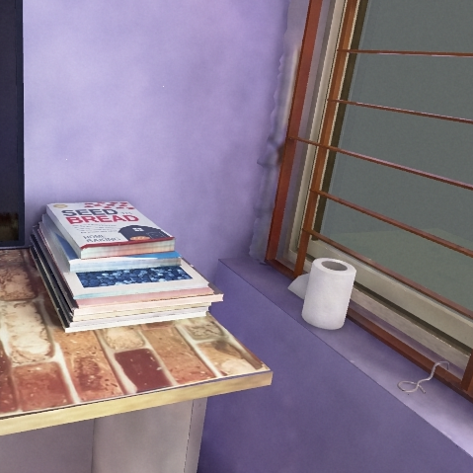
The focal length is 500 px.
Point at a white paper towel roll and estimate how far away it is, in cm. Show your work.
Pixel: (326, 308)
Edges: (311, 324), (328, 257)
Apparent size = sqrt((328 - 311)**2 + (324 - 257)**2) = 69 px
Real size ~ 11.8 cm
Depth = focal length * real size / apparent size = 500 * 11.8 / 69 = 85.5 cm
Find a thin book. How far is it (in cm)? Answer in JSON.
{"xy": [138, 316], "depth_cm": 67.5}
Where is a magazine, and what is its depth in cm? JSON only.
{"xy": [111, 278], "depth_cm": 69.0}
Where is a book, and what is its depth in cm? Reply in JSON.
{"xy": [76, 311], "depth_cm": 62.8}
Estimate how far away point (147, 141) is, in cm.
93.5
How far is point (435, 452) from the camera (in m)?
0.620
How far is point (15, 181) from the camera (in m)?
0.763
